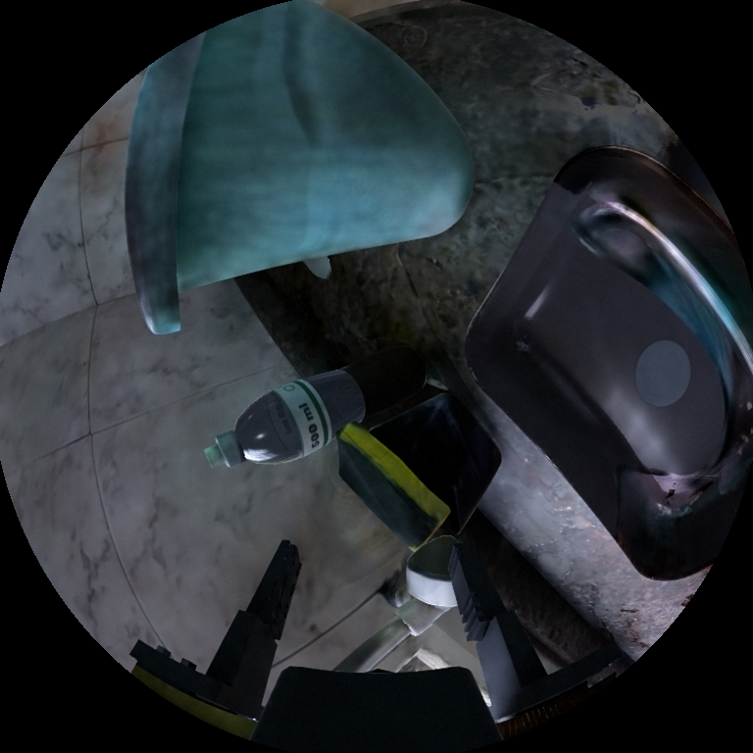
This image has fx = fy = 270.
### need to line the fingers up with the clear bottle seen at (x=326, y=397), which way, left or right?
left

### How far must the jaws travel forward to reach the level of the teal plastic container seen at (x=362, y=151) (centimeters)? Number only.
2.2

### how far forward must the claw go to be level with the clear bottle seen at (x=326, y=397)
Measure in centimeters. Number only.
13.9

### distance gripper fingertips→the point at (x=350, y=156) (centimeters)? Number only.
15.5

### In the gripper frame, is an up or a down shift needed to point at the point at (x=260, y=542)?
down

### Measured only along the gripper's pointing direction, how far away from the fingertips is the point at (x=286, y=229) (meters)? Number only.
0.021

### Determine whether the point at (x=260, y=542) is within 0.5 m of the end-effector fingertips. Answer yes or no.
Yes

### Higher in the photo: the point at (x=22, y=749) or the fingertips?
The fingertips

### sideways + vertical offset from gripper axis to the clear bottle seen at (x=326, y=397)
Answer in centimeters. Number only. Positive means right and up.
[-4.2, 2.9]

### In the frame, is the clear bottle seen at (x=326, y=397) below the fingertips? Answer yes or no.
No

